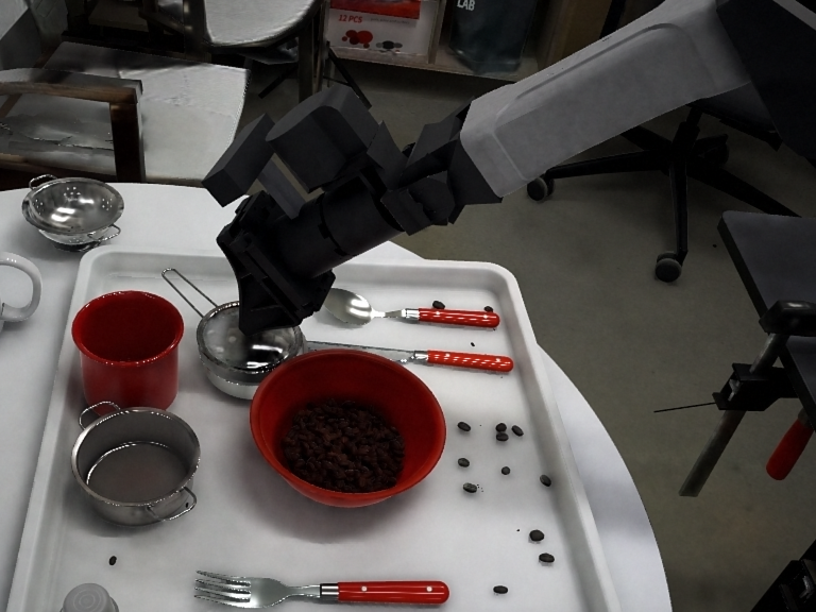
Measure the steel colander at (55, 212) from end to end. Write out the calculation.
Real size ≈ 9.6 cm
Edge pixels: (22, 209), (118, 218)
Apparent size = √((118 - 22)² + (218 - 209)²) = 96 px
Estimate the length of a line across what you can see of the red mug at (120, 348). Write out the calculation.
Real size ≈ 8.3 cm
Edge pixels: (77, 348), (178, 350)
Apparent size = √((178 - 77)² + (350 - 348)²) = 101 px
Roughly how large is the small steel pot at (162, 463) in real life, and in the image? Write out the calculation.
Real size ≈ 9.5 cm
Edge pixels: (71, 460), (195, 471)
Apparent size = √((195 - 71)² + (471 - 460)²) = 124 px
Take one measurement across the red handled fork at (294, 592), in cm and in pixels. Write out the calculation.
Real size ≈ 19.0 cm
Edge pixels: (194, 588), (447, 599)
Apparent size = √((447 - 194)² + (599 - 588)²) = 253 px
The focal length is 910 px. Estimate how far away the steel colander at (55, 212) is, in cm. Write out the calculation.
Distance from the camera = focal length · real size / apparent size = 910 · 9.6 / 96 = 91.0 cm
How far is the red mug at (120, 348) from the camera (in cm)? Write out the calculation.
Distance from the camera = focal length · real size / apparent size = 910 · 8.3 / 101 = 74.8 cm
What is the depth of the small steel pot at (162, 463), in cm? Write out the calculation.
Distance from the camera = focal length · real size / apparent size = 910 · 9.5 / 124 = 69.7 cm
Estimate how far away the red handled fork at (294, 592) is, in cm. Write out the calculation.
Distance from the camera = focal length · real size / apparent size = 910 · 19.0 / 253 = 68.3 cm
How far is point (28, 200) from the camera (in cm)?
93.7
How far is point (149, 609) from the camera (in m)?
0.662
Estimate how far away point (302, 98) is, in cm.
249.6
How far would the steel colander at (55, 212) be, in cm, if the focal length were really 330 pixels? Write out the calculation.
Distance from the camera = focal length · real size / apparent size = 330 · 9.6 / 96 = 33.0 cm
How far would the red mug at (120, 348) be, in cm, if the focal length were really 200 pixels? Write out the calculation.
Distance from the camera = focal length · real size / apparent size = 200 · 8.3 / 101 = 16.4 cm
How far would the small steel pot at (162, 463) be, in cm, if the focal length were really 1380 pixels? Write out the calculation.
Distance from the camera = focal length · real size / apparent size = 1380 · 9.5 / 124 = 105.7 cm
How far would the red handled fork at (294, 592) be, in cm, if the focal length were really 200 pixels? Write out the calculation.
Distance from the camera = focal length · real size / apparent size = 200 · 19.0 / 253 = 15.0 cm
